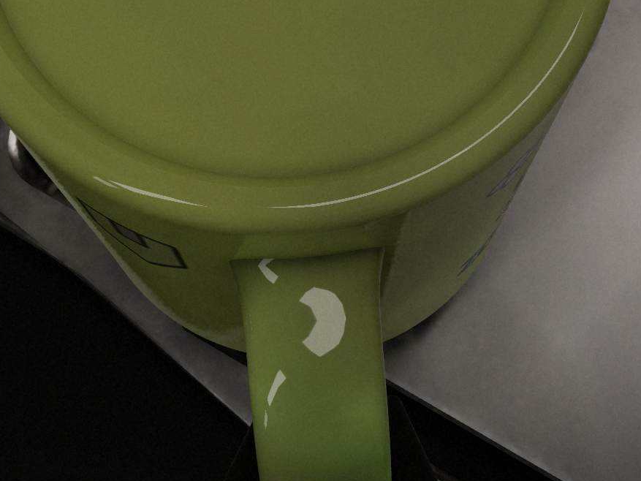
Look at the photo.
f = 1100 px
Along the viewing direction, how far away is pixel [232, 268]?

Around 137mm

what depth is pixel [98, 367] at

Around 259mm

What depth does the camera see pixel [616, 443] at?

Around 223mm

